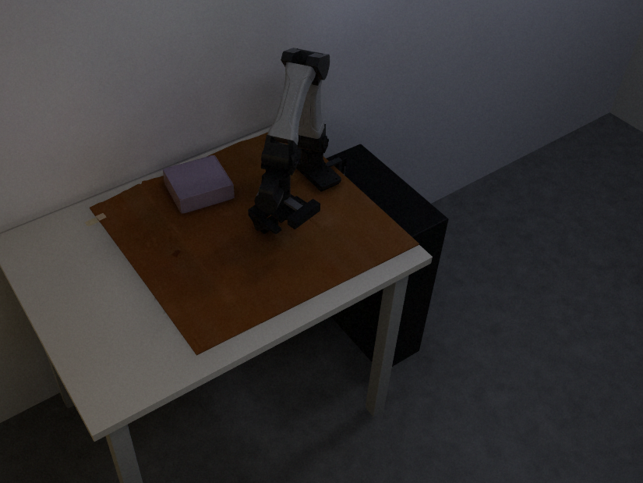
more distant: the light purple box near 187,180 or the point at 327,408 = the point at 327,408
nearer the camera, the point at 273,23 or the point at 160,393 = the point at 160,393
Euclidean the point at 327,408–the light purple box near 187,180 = 3 ft
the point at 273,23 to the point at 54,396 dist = 5 ft
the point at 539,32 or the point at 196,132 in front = the point at 196,132
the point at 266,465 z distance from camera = 7 ft
